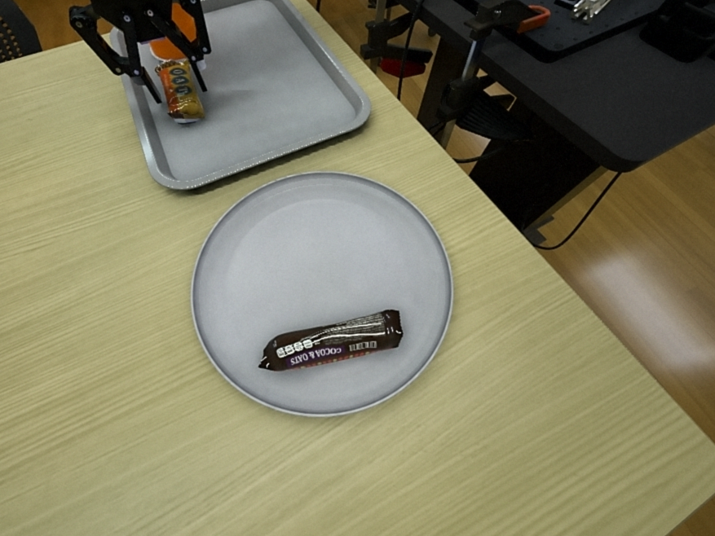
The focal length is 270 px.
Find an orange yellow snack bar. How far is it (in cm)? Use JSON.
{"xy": [181, 76], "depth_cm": 37.8}
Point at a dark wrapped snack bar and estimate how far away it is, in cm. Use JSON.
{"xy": [374, 337], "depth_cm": 24.0}
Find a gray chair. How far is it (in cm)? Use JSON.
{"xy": [16, 23], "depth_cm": 64.4}
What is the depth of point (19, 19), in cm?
64.4
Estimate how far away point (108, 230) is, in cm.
31.8
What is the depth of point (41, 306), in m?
0.28
